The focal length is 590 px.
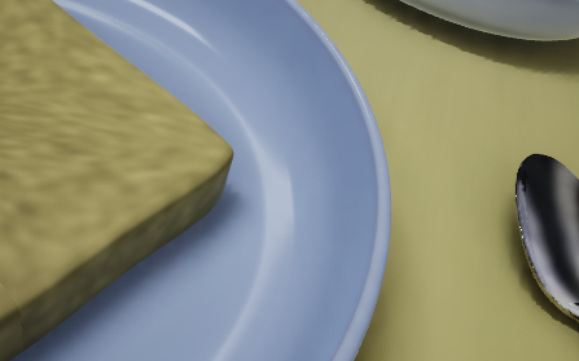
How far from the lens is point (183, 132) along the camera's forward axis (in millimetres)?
138

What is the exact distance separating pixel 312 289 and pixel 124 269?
0.041 meters

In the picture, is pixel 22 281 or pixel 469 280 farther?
pixel 469 280

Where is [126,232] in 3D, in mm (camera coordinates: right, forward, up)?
(-32, 116, -10)

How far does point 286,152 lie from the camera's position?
16.4cm

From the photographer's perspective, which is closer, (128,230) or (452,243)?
(128,230)

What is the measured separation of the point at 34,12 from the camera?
0.504 feet

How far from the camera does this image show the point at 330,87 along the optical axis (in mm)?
158

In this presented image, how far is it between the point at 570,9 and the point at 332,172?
0.517 feet

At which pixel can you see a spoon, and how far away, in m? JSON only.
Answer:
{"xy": [553, 203], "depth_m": 0.181}

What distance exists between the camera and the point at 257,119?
0.566 ft

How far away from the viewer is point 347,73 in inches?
6.02

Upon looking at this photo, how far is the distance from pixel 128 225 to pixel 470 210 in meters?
0.110

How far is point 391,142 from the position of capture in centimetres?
19.5

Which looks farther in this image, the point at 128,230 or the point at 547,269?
the point at 547,269

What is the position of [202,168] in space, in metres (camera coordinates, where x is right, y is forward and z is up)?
(-0.019, 0.132, 0.003)

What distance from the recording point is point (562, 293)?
6.48 inches

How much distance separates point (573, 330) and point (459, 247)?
0.038 metres
